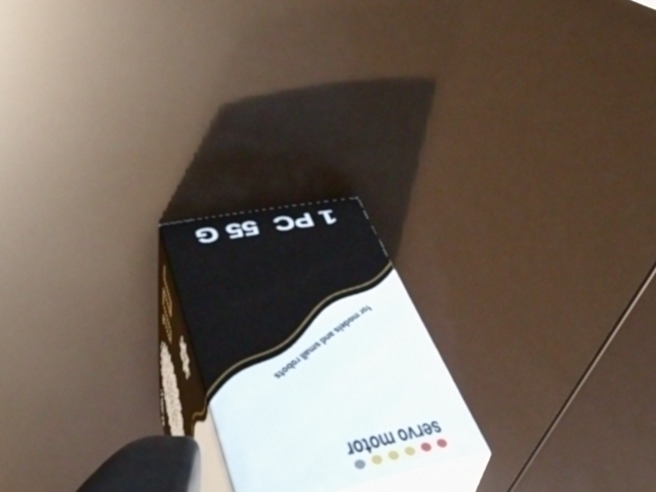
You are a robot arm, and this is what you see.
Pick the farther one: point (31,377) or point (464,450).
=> point (31,377)
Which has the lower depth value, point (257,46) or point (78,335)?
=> point (257,46)
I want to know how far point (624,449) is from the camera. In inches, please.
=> 11
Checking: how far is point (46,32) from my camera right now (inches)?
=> 5
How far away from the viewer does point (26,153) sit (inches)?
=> 6
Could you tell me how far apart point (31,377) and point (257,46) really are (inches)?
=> 3
